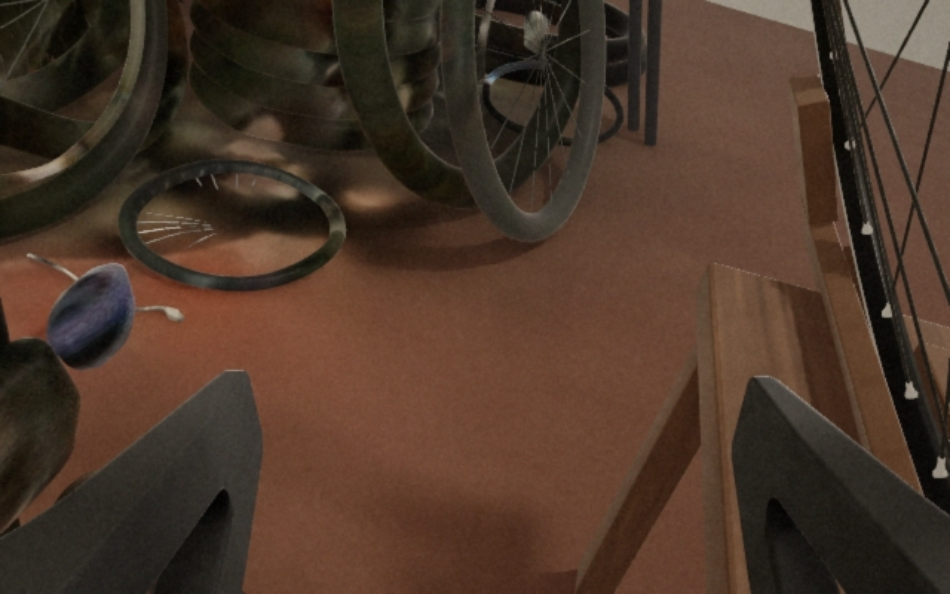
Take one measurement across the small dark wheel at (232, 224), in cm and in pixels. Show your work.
Real span ≈ 30.0 cm
Opposite edges: (117, 224), (345, 224)
Apparent span = 345 - 117 = 228 px
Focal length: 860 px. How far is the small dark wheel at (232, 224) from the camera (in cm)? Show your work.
Depth = focal length · real span / apparent span = 860 · 30.0 / 228 = 113.2 cm
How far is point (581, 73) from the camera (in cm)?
150.0
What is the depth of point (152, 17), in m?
1.248
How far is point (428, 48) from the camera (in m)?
1.466
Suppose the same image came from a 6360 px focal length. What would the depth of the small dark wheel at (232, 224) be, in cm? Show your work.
Depth = focal length · real span / apparent span = 6360 · 30.0 / 228 = 836.8 cm
